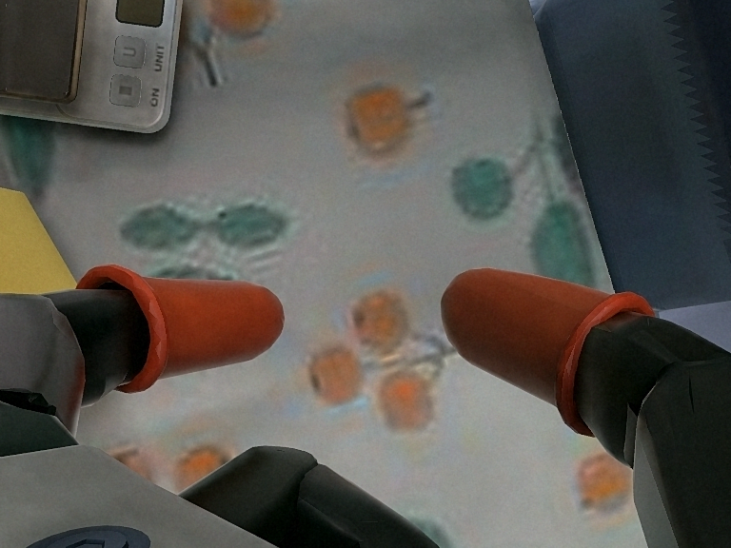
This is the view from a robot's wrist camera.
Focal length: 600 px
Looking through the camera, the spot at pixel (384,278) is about 21.0 centimetres away.
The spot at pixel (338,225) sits 20.9 centimetres from the camera.
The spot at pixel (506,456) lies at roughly 21.4 centimetres from the camera.
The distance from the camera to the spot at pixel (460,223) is 21.1 centimetres.
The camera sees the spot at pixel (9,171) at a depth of 20.4 centimetres.
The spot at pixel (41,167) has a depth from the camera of 20.4 centimetres.
